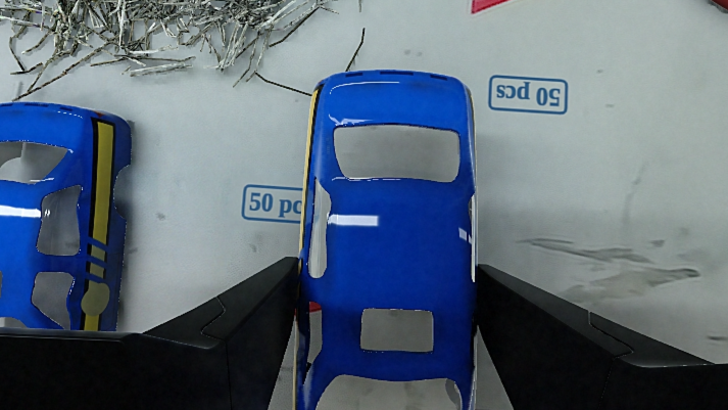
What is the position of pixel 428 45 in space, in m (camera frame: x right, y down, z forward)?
(0.027, -0.070, 0.159)

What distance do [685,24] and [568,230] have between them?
105 millimetres

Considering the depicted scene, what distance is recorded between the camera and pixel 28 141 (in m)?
0.123

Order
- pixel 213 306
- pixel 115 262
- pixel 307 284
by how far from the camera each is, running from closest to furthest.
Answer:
pixel 213 306 < pixel 307 284 < pixel 115 262

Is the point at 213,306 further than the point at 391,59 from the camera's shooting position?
No

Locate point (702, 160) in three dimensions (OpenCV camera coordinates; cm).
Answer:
(14.3, -1.9, 16.3)

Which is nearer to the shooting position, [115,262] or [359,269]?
[359,269]

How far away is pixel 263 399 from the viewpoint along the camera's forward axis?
0.256 ft

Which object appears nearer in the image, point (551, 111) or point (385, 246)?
point (385, 246)

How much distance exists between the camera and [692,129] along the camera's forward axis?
163 mm

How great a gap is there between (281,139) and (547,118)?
117 mm

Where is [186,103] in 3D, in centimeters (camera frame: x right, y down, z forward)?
(-7.9, -4.5, 15.2)

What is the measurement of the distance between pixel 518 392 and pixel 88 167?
157mm

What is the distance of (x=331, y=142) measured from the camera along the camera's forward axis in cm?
9.1

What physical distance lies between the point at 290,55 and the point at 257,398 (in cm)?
13.4

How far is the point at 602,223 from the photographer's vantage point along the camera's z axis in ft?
0.523

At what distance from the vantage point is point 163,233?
0.491 feet

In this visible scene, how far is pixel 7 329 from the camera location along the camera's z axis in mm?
34

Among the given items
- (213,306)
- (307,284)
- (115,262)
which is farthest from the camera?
(115,262)

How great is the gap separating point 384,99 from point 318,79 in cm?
7.1

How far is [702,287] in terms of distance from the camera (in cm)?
16.1

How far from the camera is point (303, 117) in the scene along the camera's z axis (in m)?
0.155

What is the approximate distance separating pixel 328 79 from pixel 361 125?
17mm
